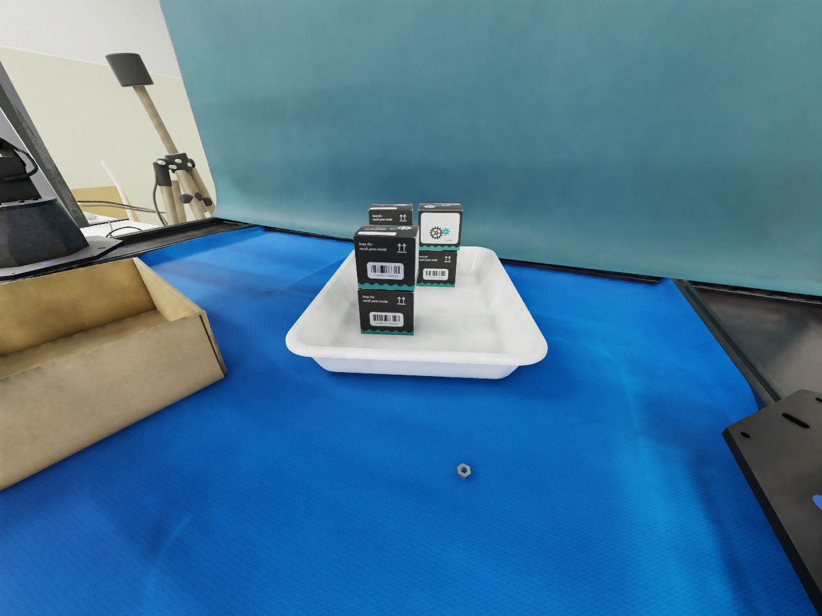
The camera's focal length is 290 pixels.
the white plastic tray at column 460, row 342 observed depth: 31 centimeters
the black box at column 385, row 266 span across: 6 centimeters
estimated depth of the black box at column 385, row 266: 28 centimeters
